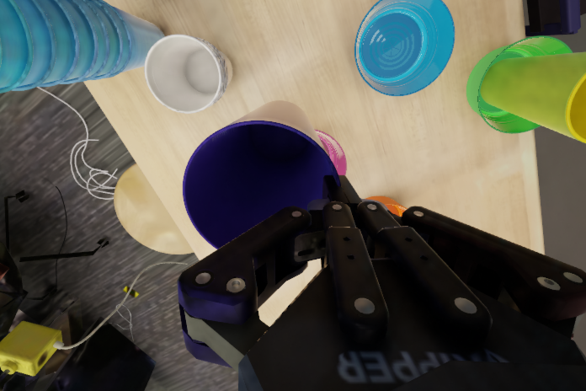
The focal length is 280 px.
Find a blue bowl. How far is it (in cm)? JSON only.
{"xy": [402, 54], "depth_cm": 38.8}
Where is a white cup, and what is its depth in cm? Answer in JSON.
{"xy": [199, 61], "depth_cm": 36.7}
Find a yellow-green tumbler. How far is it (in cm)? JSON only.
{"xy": [549, 95], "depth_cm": 28.2}
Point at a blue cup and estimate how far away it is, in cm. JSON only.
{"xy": [66, 37], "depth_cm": 20.5}
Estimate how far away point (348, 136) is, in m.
0.44
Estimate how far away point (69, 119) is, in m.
1.40
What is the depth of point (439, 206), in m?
0.48
